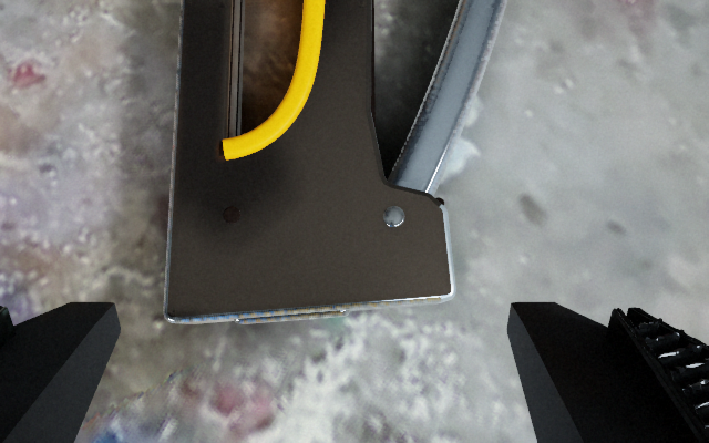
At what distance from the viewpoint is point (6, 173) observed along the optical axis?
0.187m

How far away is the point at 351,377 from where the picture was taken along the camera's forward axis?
0.176 meters

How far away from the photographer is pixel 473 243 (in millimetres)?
184

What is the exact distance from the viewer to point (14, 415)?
0.089m

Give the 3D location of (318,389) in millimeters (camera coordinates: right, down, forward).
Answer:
(-11, 50, 176)

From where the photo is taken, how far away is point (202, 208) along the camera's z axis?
162 millimetres

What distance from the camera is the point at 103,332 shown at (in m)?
0.118

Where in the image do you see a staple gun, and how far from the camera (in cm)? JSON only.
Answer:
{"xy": [378, 239], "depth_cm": 16.1}

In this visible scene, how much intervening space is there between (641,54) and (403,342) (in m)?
0.123

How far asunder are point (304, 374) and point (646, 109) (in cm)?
13.8

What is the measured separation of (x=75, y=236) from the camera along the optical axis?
18.4 cm

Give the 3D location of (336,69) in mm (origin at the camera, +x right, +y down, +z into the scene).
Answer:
(-5, -44, 170)

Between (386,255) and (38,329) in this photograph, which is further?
(386,255)

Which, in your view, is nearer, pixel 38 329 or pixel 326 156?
pixel 38 329

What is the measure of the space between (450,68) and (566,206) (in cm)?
5.7

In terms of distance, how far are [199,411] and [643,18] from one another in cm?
19.0

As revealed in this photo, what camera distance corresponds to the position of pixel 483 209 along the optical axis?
0.186 metres

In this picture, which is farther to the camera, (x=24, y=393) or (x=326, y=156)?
(x=326, y=156)
